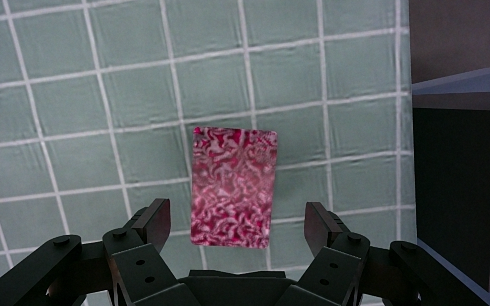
Q: How far must the end effector travel sideways and vertically to aim directly at the pink patterned card near (x=243, y=180) in m? Answer in JSON. Positive means right and down.
A: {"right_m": 0.004, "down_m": -0.009}
Q: Given the gripper's current pointing direction, how far ahead of the fingertips is the pink patterned card near (x=243, y=180) in m? Answer in JSON.
A: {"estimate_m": 0.033}
Q: For the TCP to reach the point at (x=25, y=78), what translation is needed in the TCP frame in m? Answer in JSON. Use signs: + is right and down and forward.
A: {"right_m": -0.136, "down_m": -0.078, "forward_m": 0.036}
Q: Compute the distance along the gripper's forward axis from the finger tips to the point at (x=174, y=160). [m] Answer in JSON.
A: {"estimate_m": 0.034}
